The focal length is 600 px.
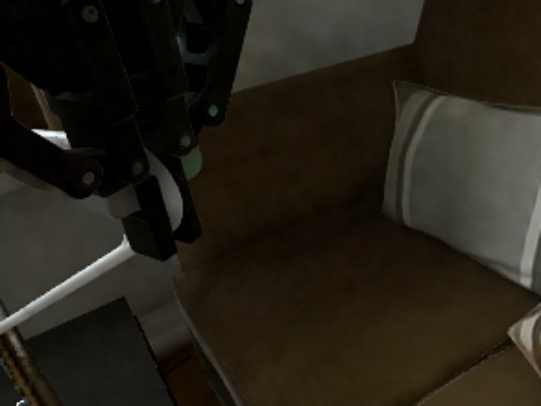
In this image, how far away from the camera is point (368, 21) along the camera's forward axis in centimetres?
176.2

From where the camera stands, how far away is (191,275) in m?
1.314

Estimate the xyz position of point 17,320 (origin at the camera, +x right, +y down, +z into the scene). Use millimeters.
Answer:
(-147, 71, 422)

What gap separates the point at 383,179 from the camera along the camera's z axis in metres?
1.416

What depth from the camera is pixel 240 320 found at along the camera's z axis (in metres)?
1.117

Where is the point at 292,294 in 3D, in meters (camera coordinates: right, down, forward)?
(0.051, 0.165, 1.127)

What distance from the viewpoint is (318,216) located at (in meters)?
1.374

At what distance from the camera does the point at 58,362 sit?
116.7cm

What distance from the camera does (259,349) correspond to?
1.016 meters

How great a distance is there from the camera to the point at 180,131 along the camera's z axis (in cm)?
24.5
